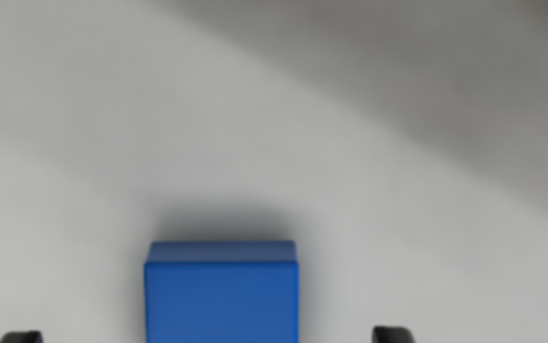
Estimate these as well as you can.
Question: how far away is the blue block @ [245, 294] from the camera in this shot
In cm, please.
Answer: 20.6 centimetres or so.

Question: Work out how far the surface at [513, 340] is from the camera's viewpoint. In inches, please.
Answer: The camera is 8.9 inches from the surface at [513, 340].

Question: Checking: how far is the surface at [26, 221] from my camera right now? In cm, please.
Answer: It's roughly 21.8 centimetres from the lens.

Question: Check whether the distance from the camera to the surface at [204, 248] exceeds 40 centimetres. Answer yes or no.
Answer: No

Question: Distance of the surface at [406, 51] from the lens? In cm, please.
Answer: The camera is 21.2 centimetres from the surface at [406, 51].

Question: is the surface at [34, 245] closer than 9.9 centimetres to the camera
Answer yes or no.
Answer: No

